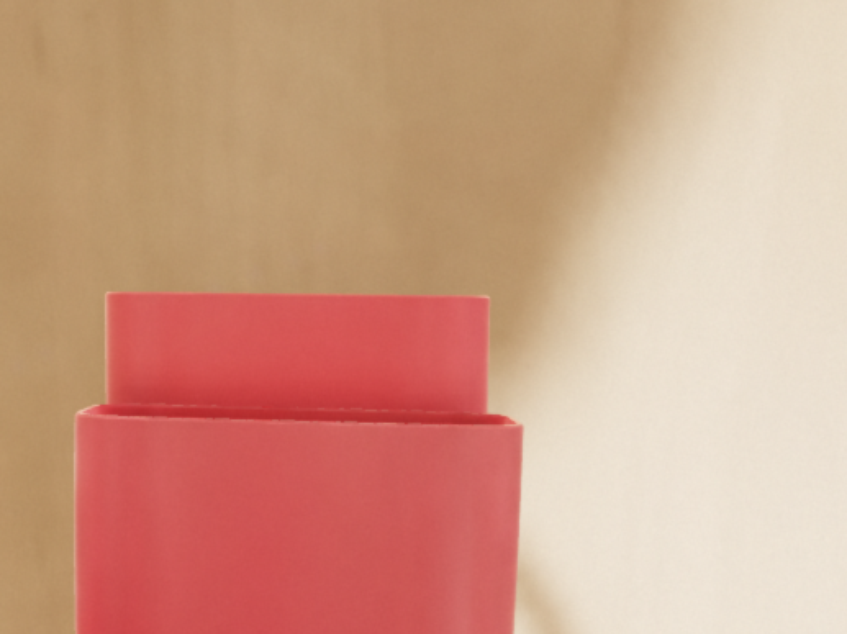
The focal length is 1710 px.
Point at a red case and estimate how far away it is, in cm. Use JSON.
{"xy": [246, 330], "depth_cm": 17.3}
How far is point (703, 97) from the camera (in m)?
0.29
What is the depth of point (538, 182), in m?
0.29
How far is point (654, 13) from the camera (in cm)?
28.5
